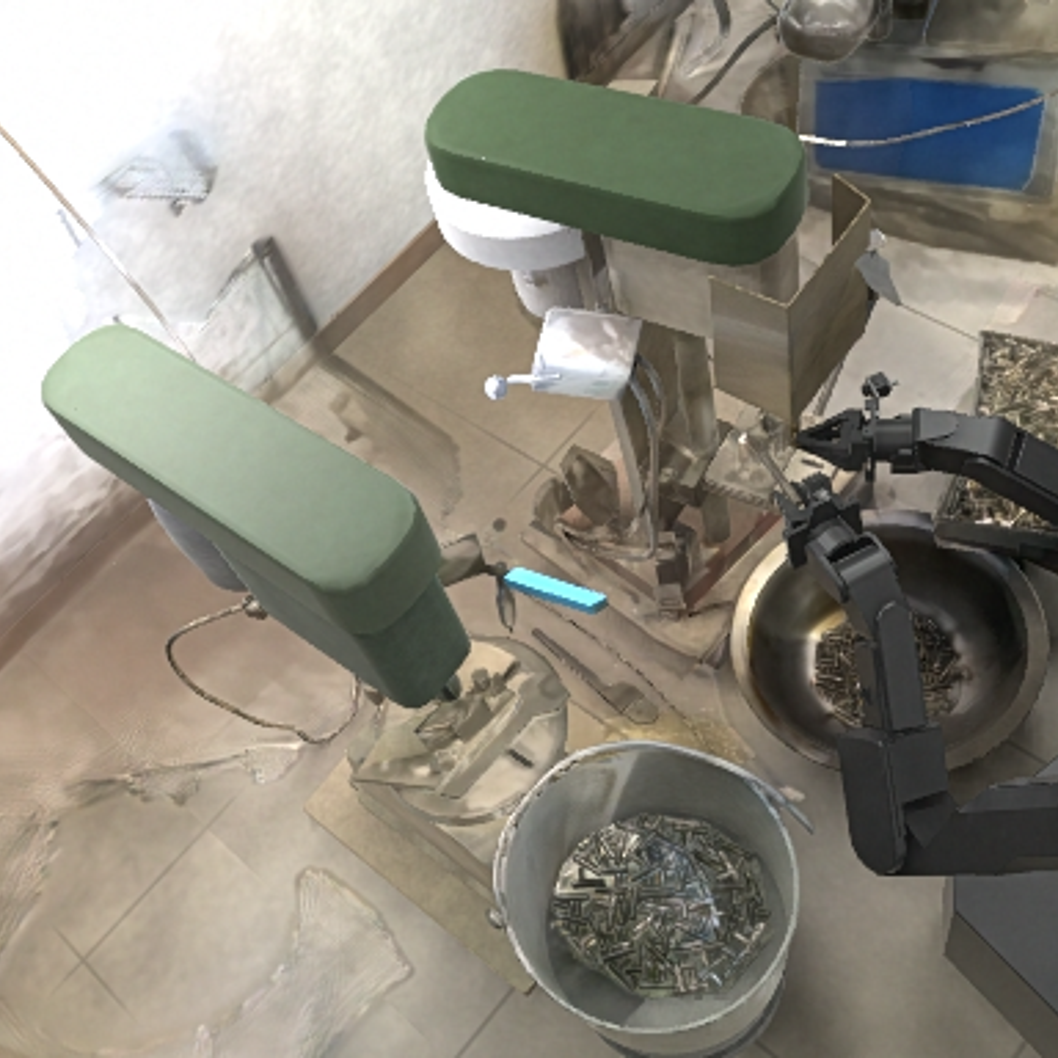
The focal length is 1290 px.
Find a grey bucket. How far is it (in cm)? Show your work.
Location: (579, 800)
Opposite edges: (496, 854), (793, 933)
Size in pixels = √((793 − 496)² + (933 − 854)²) = 307 px
Physical size ≈ 42.9 cm
Distance from the camera = focal length × physical size / size in pixels = 1290 × 42.9 / 307 = 180.3 cm
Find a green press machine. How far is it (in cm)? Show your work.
Location: (654, 185)
Opposite edges: (433, 111), (813, 396)
Size in pixels = √((813 − 433)² + (396 − 111)²) = 475 px
Physical size ≈ 57.2 cm
Distance from the camera = focal length × physical size / size in pixels = 1290 × 57.2 / 475 = 155.3 cm
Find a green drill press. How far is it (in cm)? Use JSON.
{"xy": [301, 571], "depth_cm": 127.6}
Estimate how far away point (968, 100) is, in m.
2.39
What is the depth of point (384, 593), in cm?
128.4
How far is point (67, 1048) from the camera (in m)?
2.09
